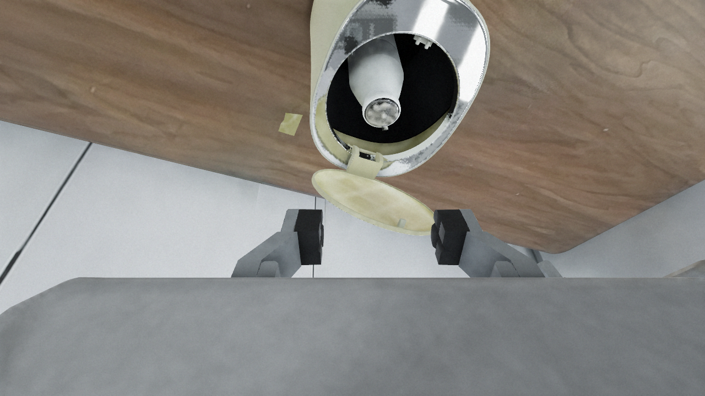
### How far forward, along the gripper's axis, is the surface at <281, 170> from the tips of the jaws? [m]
0.341 m.

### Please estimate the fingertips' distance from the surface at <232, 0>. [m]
0.303 m.

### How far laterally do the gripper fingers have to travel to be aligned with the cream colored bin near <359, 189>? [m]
Left 0.006 m.

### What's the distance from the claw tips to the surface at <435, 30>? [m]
0.151 m.

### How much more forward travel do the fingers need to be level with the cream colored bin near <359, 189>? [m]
0.094 m.

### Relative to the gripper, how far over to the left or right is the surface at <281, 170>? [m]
Left 0.124 m.

